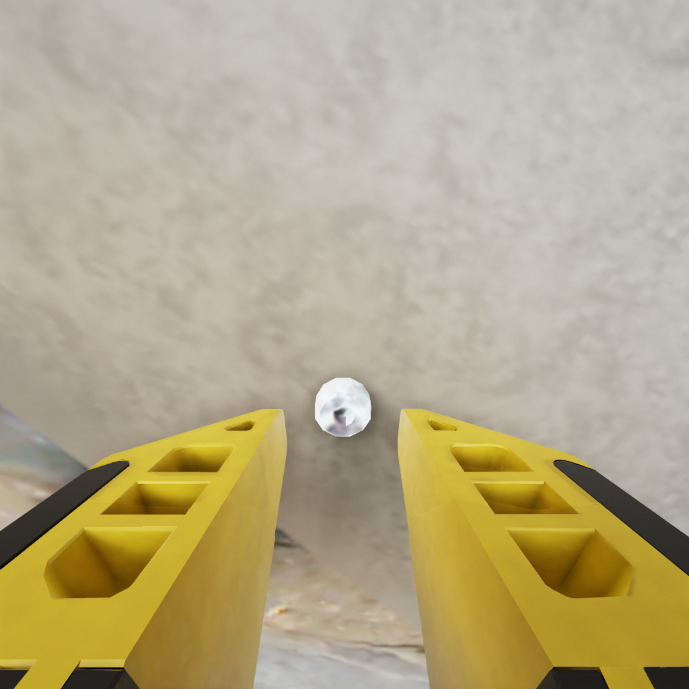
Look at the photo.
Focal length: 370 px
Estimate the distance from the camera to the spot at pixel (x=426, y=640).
7.0 cm
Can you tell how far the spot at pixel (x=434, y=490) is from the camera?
6.2 cm
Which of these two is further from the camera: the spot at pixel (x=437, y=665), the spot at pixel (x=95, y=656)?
the spot at pixel (x=437, y=665)
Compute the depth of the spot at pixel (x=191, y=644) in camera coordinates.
4.2 cm
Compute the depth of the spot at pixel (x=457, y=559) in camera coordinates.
5.1 cm
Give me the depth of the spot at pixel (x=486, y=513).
4.8 cm
